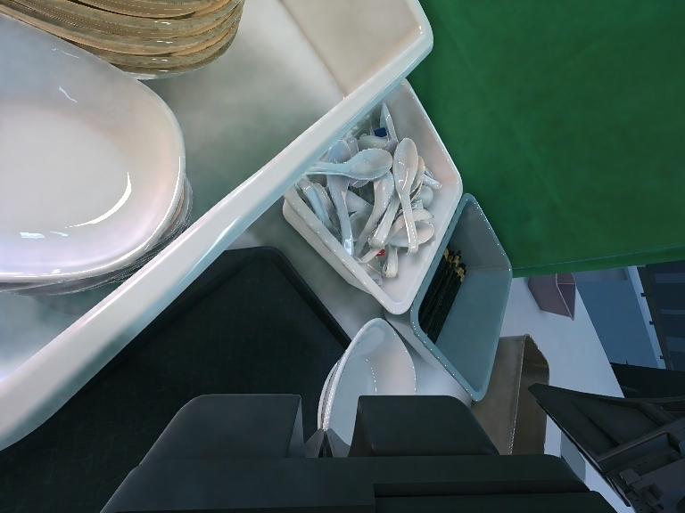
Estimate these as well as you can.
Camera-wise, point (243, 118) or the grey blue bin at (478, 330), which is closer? I'd say point (243, 118).
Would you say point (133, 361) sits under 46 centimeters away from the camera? Yes.
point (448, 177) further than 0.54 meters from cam No.
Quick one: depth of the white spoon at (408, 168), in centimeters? Depth: 34.0 centimeters.
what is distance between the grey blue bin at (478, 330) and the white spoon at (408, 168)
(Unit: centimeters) My estimate is 33.6 centimeters.
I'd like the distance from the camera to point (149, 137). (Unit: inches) I'd say 5.7 inches.
